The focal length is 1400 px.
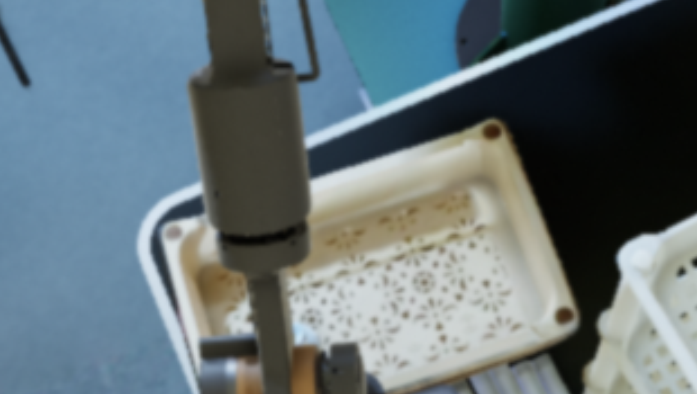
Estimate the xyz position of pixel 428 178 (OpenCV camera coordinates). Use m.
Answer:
(0.067, -0.015, 1.176)

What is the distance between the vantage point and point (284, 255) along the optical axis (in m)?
0.800

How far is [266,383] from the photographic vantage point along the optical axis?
83.0 centimetres

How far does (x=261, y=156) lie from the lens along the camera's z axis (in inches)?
30.44

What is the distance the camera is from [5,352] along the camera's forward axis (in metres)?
2.036

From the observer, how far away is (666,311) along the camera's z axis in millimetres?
878

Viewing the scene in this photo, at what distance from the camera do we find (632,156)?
1.267m

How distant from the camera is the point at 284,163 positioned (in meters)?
0.781

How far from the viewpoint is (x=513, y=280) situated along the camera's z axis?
115.7 cm

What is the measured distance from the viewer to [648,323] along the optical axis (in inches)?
40.20
